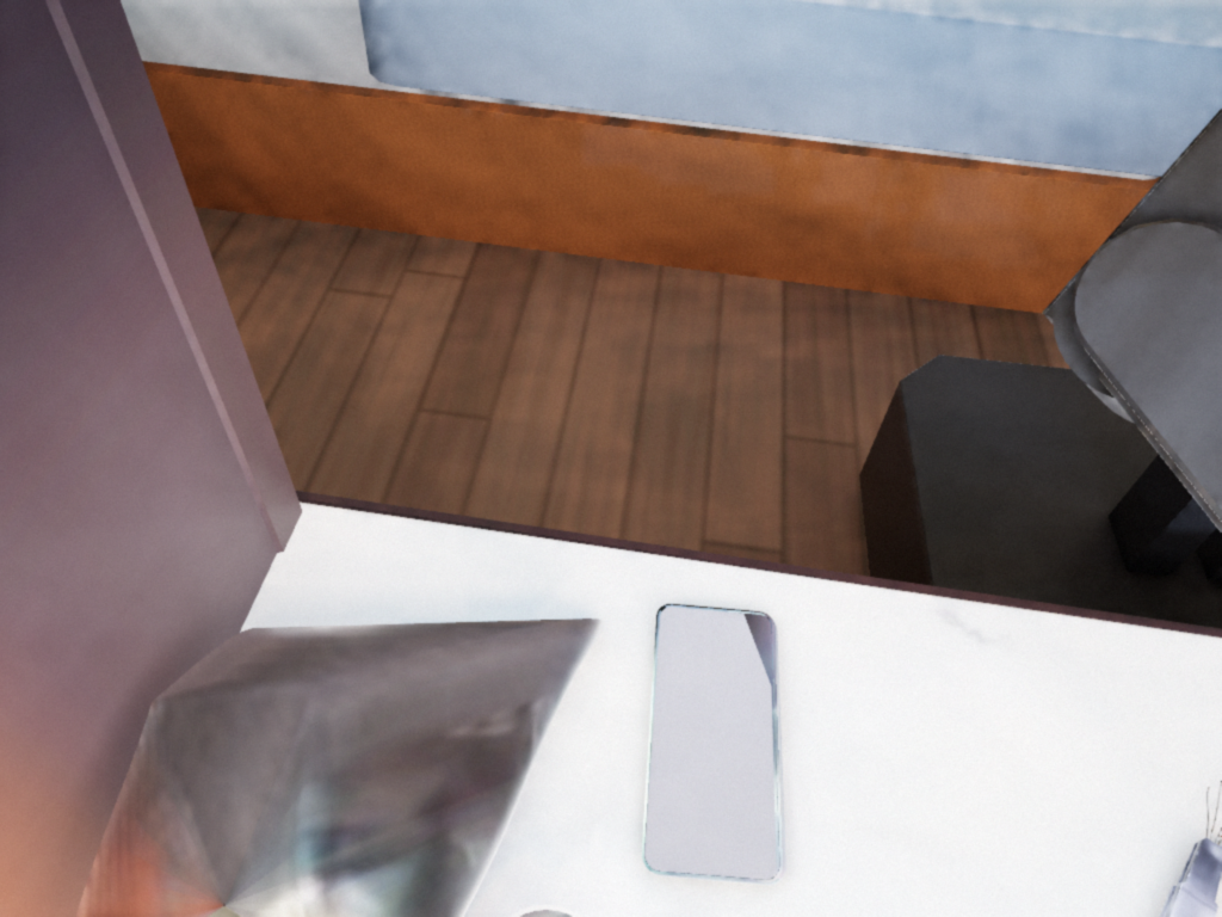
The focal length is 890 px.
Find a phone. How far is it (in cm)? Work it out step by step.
Position in the image: (705, 807)
Opposite edges: (712, 881), (729, 609)
Size in the image = sqrt((729 - 712)**2 + (881 - 609)**2) = 273 px
Real size ~ 17.2 cm
Distance = focal length * real size / size in the image = 890 * 17.2 / 273 = 56.1 cm
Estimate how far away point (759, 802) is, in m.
0.520
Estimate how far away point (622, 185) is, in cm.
162.1
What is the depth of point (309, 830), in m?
0.413
